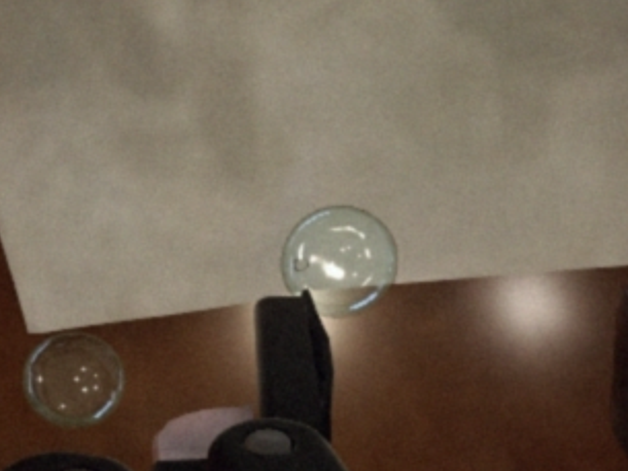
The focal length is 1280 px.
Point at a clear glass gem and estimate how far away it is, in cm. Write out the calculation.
Location: (349, 260)
Endpoints: (300, 222), (380, 302)
Apparent span = sqrt((380 - 300)**2 + (302 - 222)**2) = 113 px
Real span ~ 1.9 cm
Distance from the camera = focal length * real span / apparent span = 1280 * 1.9 / 113 = 21.5 cm
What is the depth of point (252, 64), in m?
0.209
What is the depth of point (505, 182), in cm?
21.6
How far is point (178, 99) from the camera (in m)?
0.210
